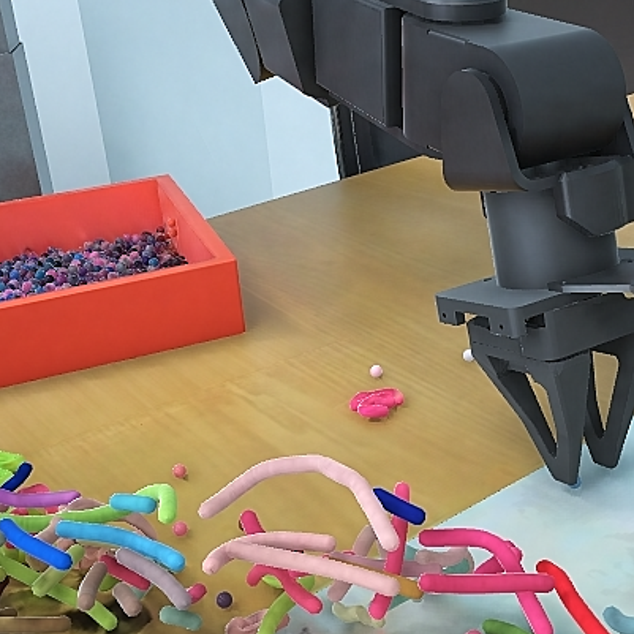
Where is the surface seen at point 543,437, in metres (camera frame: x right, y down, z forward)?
(0.110, 0.058, 0.480)

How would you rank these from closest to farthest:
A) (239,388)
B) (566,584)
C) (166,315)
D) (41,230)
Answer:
(566,584) → (239,388) → (166,315) → (41,230)

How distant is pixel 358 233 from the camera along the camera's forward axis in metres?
0.860

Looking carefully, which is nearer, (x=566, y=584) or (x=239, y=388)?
(x=566, y=584)

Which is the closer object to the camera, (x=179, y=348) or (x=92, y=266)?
(x=179, y=348)

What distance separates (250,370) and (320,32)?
8.38 inches

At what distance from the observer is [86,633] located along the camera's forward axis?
42.6cm

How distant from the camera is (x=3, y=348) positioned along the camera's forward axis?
63.8 cm

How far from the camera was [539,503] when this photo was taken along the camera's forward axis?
1.573 ft

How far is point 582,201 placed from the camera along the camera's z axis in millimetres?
423

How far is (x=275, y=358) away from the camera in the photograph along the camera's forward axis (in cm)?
65.2

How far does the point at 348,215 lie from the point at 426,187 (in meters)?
0.102

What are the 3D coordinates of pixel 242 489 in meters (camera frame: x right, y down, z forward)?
(-0.029, 0.068, 0.392)

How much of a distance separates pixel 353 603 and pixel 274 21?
1.152 ft

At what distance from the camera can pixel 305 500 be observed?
0.501 m

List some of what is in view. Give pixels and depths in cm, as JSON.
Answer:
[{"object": "pink coiled strand", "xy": [361, 400], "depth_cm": 57.8}]

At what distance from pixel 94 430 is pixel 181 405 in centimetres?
5.3

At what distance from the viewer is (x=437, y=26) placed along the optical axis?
0.463m
